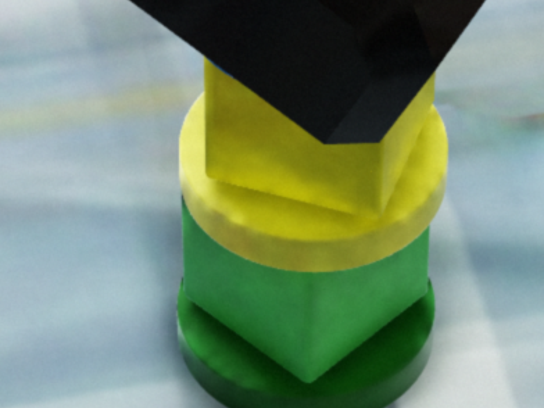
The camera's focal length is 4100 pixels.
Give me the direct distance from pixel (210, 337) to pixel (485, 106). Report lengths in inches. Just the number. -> 3.2
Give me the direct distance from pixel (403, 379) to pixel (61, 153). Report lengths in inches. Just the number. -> 3.3
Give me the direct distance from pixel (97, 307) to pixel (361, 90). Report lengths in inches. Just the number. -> 8.1
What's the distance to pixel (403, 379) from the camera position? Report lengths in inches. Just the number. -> 27.1
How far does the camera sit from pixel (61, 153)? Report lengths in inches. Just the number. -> 28.8
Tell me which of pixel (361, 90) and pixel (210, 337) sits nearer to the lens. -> pixel (361, 90)
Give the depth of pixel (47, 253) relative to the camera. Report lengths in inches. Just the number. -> 28.2
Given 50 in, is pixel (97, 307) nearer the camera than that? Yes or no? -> Yes.
